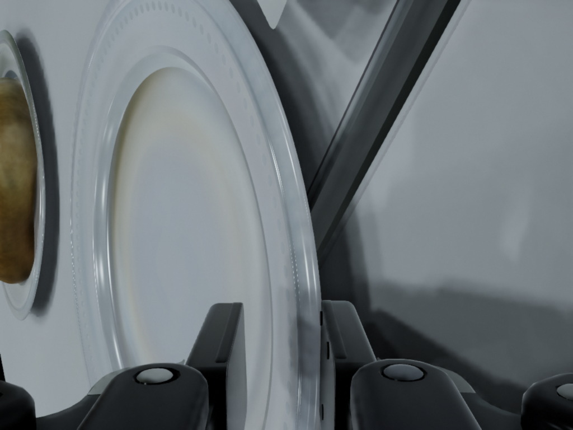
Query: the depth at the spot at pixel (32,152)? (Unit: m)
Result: 0.352 metres
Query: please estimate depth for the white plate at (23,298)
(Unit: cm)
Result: 38.6 centimetres
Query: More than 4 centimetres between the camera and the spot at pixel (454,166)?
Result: Yes
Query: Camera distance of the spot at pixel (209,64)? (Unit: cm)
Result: 14.9 centimetres
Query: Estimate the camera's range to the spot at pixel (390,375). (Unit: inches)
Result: 2.7 inches
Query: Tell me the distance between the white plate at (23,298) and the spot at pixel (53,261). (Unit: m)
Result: 0.054 metres
